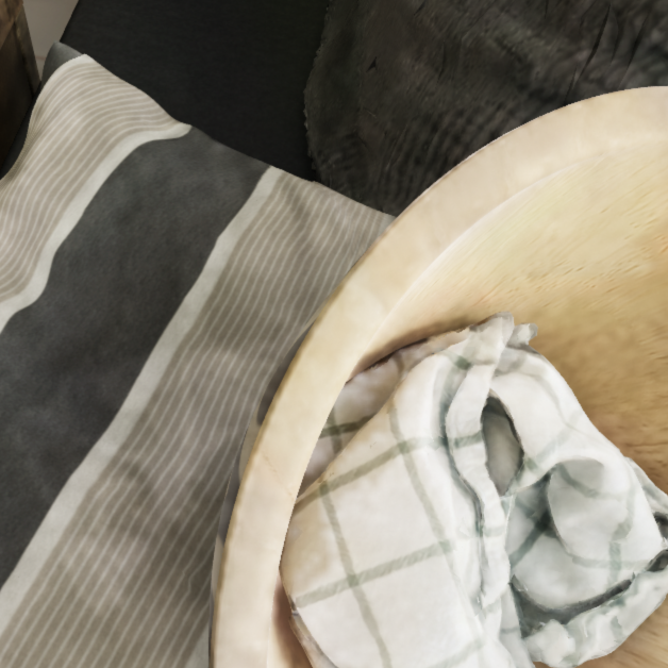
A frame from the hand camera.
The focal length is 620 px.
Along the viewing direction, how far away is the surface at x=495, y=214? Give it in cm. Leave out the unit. 20.0
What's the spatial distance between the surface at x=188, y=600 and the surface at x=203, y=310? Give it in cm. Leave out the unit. 14.1
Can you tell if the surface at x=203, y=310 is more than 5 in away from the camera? Yes
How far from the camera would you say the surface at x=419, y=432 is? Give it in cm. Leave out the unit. 25.0
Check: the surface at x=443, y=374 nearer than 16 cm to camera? No
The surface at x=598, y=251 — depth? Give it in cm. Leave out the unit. 27.2
